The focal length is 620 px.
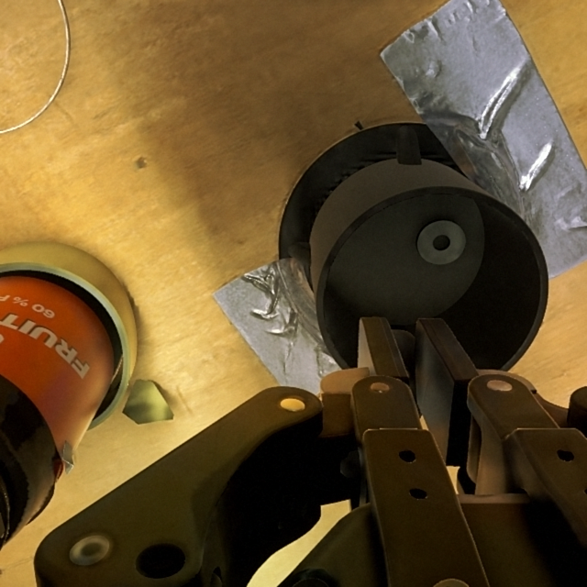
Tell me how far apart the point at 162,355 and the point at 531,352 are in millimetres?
174

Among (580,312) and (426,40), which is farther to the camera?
(580,312)

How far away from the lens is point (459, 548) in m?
0.077

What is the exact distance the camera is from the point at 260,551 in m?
0.110

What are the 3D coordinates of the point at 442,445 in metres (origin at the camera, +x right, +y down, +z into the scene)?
(0.034, 0.035, 0.142)

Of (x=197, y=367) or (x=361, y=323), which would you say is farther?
(x=197, y=367)

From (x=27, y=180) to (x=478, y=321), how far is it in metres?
0.198

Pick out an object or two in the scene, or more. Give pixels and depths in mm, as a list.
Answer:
- steel washer [452,227]: 264 mm
- thin ring [68,27]: 241 mm
- beige tape roll [85,264]: 265 mm

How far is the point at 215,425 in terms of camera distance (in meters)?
0.112

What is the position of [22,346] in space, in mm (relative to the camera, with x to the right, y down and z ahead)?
(-91, 18, 208)

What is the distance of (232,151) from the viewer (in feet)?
0.854

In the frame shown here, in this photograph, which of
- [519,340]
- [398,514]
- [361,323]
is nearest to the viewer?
[398,514]

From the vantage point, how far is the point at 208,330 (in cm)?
28.9

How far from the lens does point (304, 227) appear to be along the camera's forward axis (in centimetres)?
26.6

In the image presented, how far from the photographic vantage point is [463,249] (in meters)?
0.267

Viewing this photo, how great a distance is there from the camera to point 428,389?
0.503 ft

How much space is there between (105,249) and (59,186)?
0.033m

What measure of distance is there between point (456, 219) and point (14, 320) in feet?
0.589
